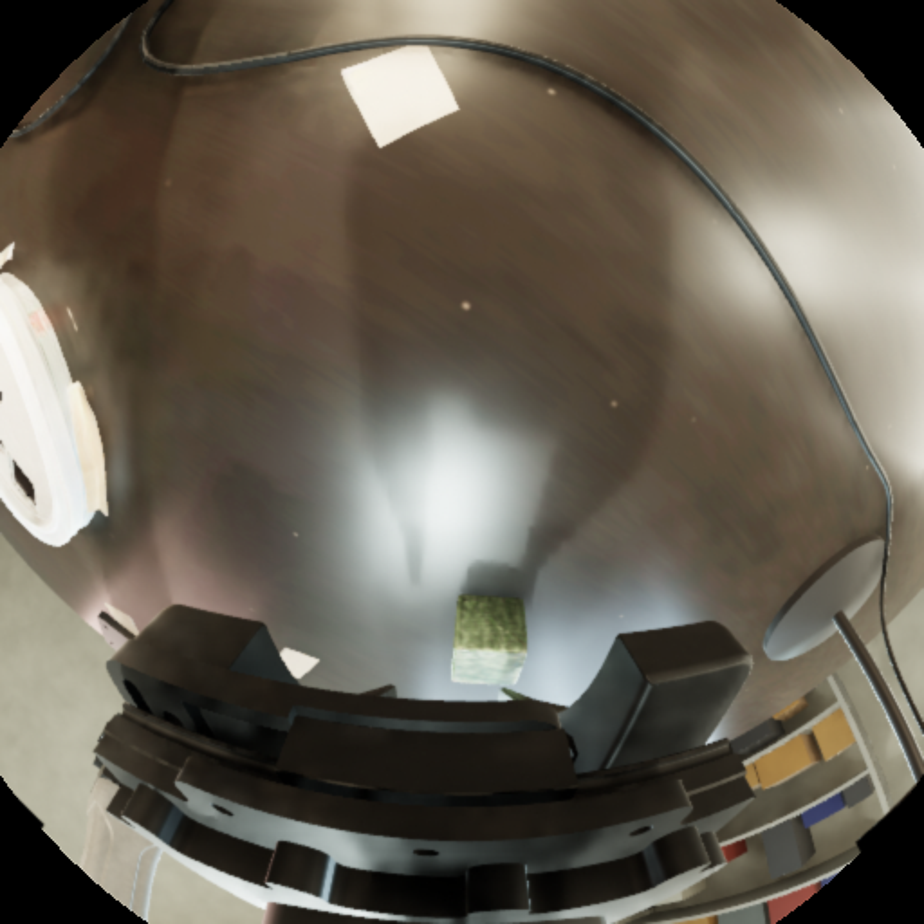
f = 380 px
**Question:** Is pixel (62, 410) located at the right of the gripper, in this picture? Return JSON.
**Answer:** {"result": false}

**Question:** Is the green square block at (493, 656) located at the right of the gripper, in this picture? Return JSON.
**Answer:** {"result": true}

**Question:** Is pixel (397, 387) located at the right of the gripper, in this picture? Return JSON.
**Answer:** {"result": false}

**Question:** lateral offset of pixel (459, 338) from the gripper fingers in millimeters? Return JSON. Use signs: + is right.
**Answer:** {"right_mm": 5}

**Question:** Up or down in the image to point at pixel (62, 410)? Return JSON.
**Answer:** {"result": "up"}

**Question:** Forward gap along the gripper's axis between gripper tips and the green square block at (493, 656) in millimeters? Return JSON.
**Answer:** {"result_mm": 5}

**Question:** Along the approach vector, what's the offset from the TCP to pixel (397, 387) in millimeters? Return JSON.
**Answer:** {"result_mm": 13}

